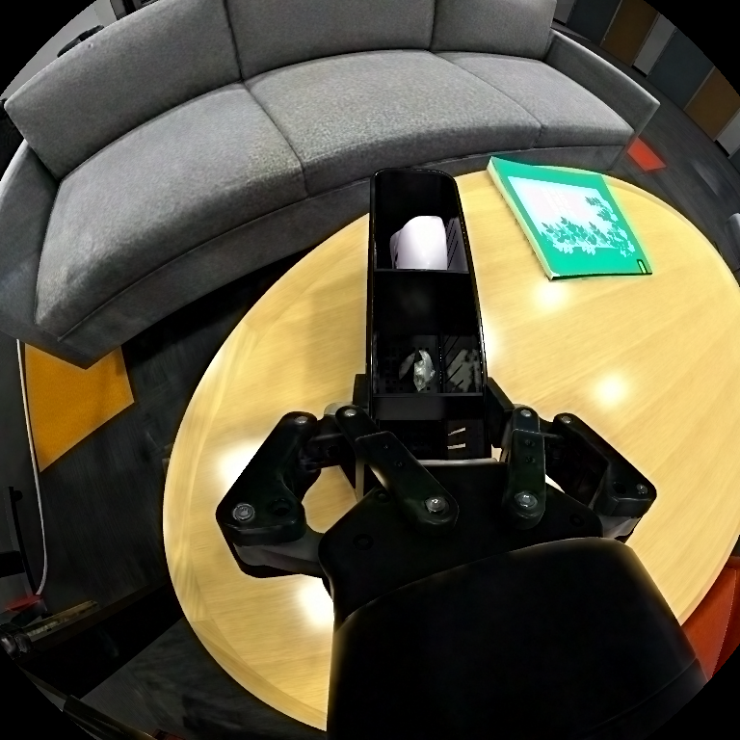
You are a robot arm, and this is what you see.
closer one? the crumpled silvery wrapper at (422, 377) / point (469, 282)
Point (469, 282) is closest.

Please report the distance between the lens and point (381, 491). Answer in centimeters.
8.6 cm or so.

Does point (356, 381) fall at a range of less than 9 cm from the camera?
nope

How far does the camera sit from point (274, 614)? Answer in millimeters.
About 212 mm from the camera.

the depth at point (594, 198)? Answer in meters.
That's 0.356 m.

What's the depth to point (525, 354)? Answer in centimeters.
That's 28.7 cm.

